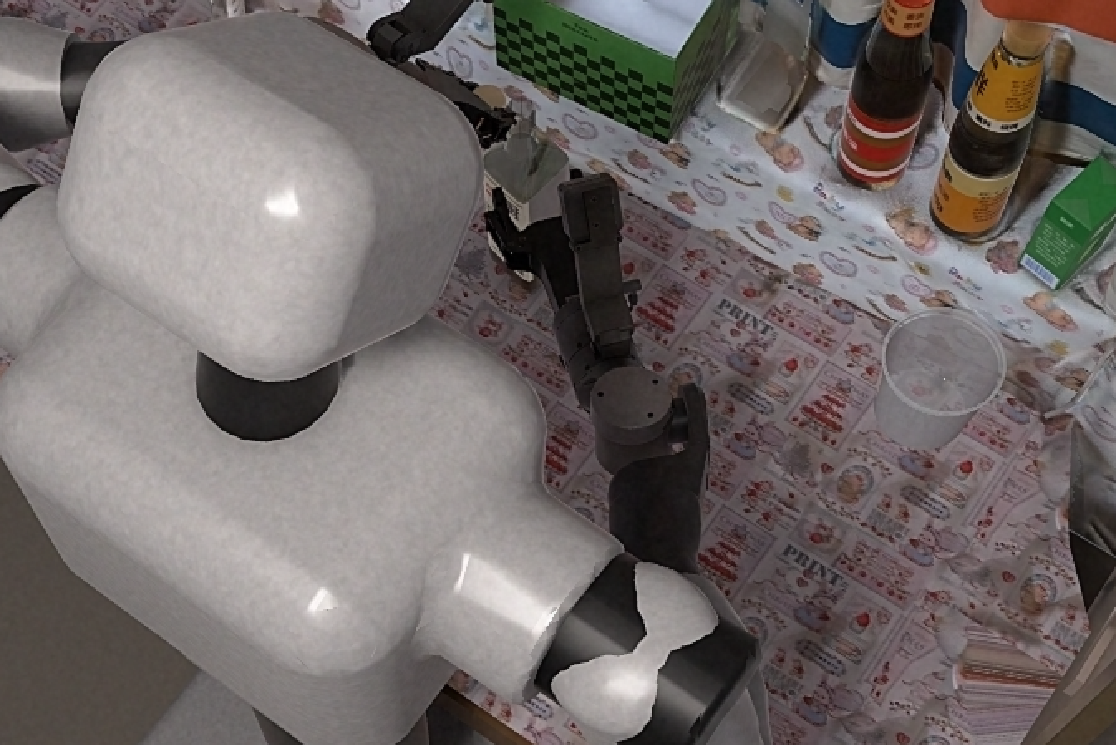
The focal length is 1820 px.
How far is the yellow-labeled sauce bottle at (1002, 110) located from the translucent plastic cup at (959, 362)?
31 centimetres

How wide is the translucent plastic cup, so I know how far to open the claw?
13 centimetres

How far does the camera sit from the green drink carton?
144 centimetres

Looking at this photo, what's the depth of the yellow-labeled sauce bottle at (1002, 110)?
140 centimetres

